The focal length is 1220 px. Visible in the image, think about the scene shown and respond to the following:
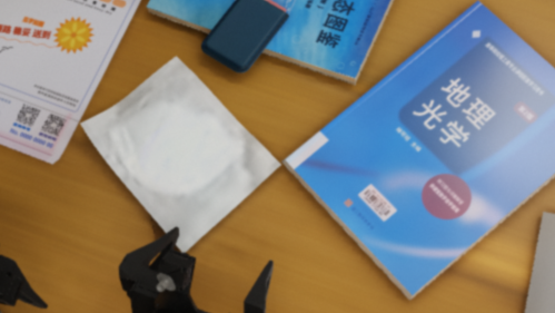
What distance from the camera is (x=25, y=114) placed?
1.37m

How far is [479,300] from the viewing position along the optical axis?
1.23 m

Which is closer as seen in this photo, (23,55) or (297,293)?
(297,293)

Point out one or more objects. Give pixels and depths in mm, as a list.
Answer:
- blue textbook (436, 118): 1299 mm
- white printed envelope (39, 52): 1398 mm
- blue card holder (237, 30): 1360 mm
- white packet (197, 164): 1315 mm

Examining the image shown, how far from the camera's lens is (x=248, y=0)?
1.37 metres

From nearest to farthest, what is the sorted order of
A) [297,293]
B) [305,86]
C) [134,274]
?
[134,274] → [297,293] → [305,86]

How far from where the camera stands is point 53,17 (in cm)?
141.4

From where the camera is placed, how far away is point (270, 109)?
4.400ft

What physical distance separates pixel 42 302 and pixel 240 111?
30.4 cm

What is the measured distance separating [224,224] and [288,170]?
0.297ft

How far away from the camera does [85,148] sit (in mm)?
1347

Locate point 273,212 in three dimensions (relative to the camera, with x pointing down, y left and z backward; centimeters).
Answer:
(5.9, 0.5, -129.4)

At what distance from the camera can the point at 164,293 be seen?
1.11 metres

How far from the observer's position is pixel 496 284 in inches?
48.70

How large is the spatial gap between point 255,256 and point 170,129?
17.4cm

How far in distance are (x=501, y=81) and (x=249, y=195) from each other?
296 mm

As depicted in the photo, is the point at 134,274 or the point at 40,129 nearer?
the point at 134,274

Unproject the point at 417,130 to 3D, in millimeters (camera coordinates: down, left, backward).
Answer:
(-27, -149, -1296)
